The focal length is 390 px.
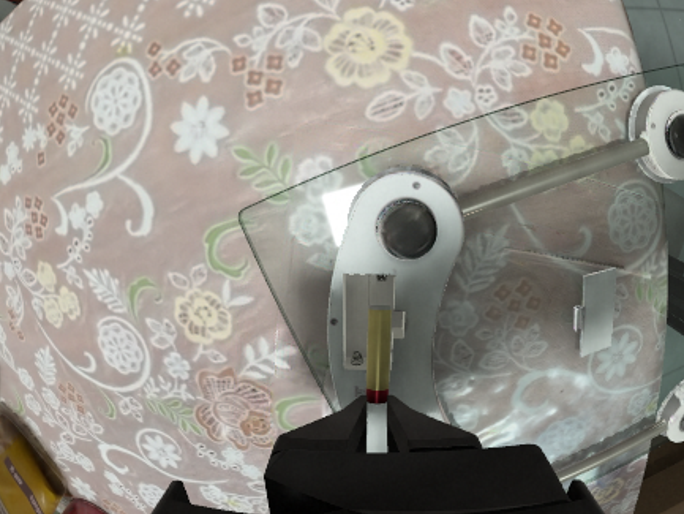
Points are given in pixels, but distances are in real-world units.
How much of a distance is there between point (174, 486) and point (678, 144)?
241 millimetres

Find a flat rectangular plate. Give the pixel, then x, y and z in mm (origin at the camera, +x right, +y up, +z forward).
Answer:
(601,296), at (137, -20, 172)

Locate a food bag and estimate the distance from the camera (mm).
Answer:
(2,487), 195 mm

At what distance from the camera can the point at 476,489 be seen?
0.071m

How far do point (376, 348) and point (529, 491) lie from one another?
0.098m

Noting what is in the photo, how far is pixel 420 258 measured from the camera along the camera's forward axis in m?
0.165

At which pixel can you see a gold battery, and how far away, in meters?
(379,328), 0.160 meters

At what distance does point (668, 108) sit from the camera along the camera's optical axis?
0.133m

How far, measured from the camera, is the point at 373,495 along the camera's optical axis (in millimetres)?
75

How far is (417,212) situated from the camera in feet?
0.516

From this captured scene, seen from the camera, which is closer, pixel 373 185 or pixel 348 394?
pixel 373 185

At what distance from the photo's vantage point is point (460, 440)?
0.087m

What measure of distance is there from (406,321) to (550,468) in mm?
105

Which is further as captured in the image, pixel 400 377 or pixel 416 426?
pixel 400 377

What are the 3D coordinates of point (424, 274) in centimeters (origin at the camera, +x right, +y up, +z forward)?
(3.6, -0.8, 16.7)

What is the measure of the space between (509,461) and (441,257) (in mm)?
100

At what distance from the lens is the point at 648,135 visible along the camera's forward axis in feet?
0.458

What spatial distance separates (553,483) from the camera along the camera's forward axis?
0.066 m

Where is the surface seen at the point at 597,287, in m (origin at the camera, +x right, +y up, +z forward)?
(0.134, -0.015, 0.171)

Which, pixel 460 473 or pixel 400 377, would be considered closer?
pixel 460 473
